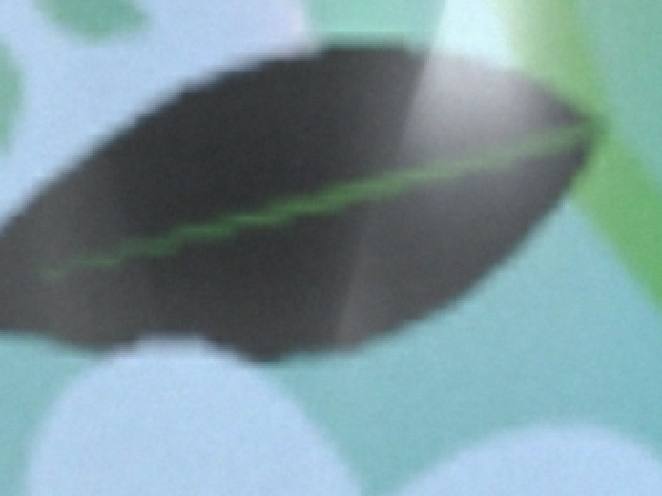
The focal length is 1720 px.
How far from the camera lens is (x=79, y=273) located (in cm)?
7.3

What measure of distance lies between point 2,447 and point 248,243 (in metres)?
0.014

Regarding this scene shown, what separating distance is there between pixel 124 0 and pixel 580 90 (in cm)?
2.0

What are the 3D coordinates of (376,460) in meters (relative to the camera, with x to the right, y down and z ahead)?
(0.002, 0.009, 0.075)

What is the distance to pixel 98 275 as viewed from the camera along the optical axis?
7.3cm

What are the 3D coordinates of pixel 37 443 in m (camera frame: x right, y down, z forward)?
(-0.013, 0.008, 0.074)

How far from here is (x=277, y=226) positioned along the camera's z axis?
73 mm

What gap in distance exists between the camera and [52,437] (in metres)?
0.074

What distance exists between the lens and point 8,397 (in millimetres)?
74

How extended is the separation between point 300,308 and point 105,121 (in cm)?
1.1

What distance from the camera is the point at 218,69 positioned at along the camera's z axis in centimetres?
7.2

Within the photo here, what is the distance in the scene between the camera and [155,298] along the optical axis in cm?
7.3

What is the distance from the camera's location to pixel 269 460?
74 millimetres

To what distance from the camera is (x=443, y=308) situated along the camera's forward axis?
7.4 centimetres

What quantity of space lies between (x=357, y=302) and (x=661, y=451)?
15 millimetres

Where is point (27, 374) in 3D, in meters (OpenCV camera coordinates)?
(-0.013, 0.005, 0.074)
